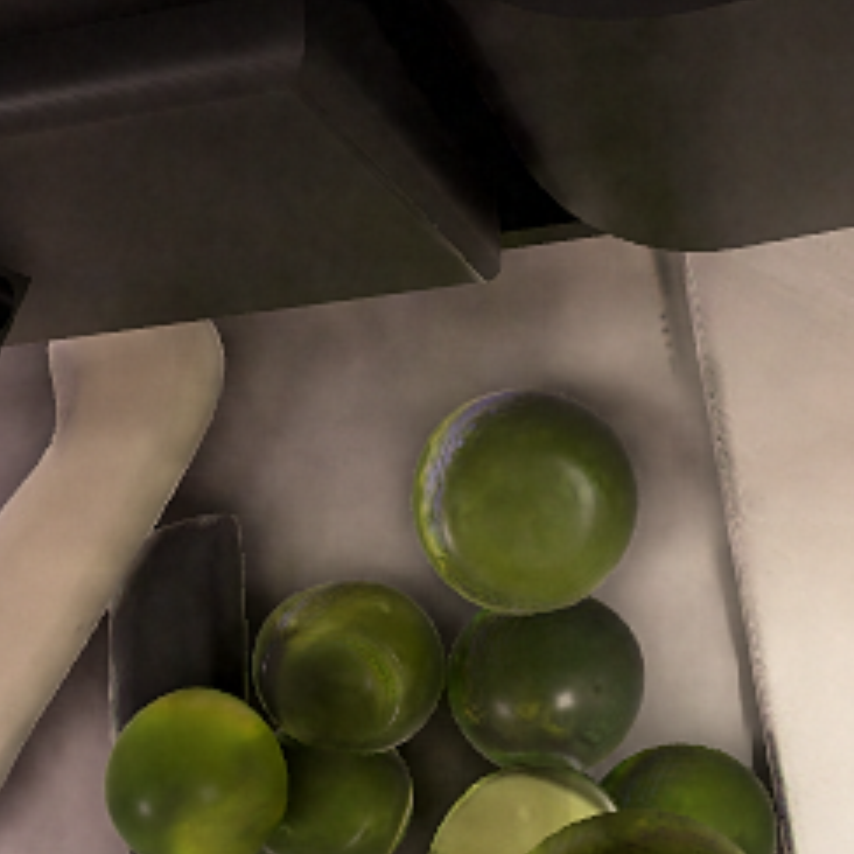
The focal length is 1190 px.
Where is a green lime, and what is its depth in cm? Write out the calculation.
Position in the image: (229, 782)
Edge pixels: (131, 850), (262, 719)
Size in pixels = sqrt((262 - 131)^2 + (850 - 719)^2) = 185 px
True size: about 3.8 cm
Depth = focal length * true size / size in pixels = 1190 * 3.8 / 185 = 24.4 cm
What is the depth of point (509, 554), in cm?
24.8
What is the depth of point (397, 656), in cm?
25.5
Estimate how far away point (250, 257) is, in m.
0.137
